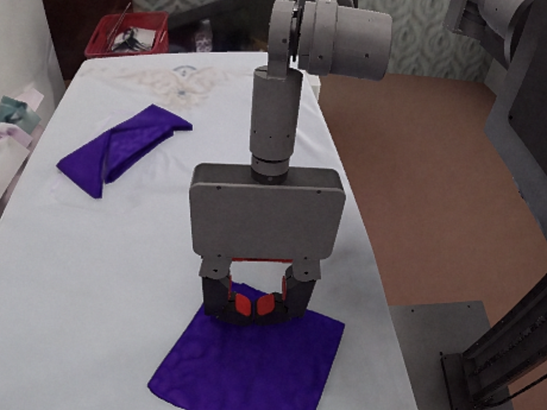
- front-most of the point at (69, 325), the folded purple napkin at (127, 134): the point at (69, 325)
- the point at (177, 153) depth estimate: 88.8 cm
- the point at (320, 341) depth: 58.9 cm
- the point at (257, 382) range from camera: 52.8 cm
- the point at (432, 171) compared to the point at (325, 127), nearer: the point at (325, 127)
